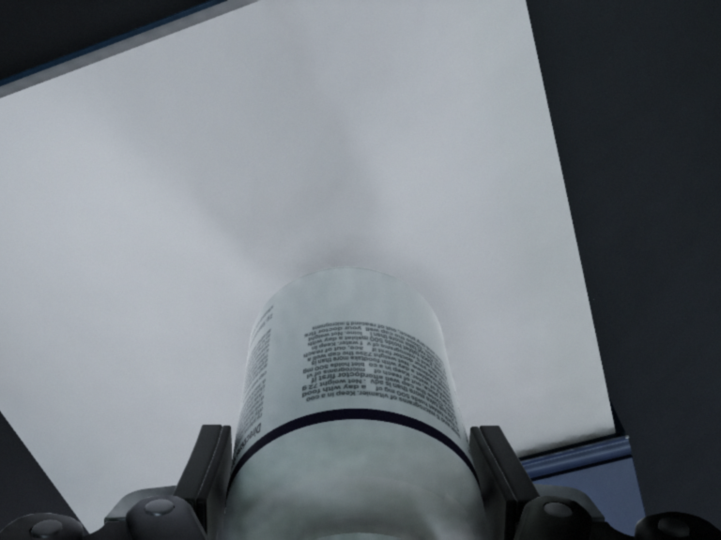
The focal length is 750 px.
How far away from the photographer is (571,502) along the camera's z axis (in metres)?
0.140

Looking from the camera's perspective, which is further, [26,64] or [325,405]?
[26,64]

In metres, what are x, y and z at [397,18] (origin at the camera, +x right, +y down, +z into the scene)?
(0.011, -0.075, 0.223)

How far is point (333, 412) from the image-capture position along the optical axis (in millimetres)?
152

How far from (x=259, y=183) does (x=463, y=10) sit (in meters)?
0.083

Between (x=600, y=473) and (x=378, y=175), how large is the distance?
0.522 ft

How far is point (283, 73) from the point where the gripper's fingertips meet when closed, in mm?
117

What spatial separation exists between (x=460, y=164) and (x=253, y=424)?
0.122m

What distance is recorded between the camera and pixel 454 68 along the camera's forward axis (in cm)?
23.2

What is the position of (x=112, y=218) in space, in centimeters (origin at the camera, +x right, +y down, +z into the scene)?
(-8.4, -1.7, 25.1)

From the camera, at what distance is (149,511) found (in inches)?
5.16

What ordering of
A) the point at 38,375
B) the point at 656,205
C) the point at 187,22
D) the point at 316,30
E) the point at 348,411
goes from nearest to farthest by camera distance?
the point at 348,411 → the point at 316,30 → the point at 187,22 → the point at 38,375 → the point at 656,205

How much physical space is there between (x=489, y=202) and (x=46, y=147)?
0.146 meters

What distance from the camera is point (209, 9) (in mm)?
252

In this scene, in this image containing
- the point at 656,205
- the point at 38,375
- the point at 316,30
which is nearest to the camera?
the point at 316,30

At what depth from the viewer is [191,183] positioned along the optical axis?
246mm

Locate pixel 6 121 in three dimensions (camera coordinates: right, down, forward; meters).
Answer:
(-0.112, -0.047, 0.232)

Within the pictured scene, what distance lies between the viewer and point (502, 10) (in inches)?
8.81

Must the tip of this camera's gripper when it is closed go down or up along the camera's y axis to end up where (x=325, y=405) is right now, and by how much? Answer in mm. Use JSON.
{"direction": "up", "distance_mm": 18}

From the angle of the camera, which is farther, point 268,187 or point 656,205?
point 656,205

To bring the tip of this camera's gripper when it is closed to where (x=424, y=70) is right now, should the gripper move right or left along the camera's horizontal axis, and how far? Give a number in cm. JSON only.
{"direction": "right", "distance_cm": 2.2}

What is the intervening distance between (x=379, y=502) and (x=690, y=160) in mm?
216

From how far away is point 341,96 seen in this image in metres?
0.234

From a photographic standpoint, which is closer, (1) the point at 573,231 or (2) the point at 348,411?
(2) the point at 348,411

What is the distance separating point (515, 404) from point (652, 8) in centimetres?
15.3

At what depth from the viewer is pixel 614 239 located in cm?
31.2

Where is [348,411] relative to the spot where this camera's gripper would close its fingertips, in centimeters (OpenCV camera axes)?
(0.0, -1.7, -3.3)
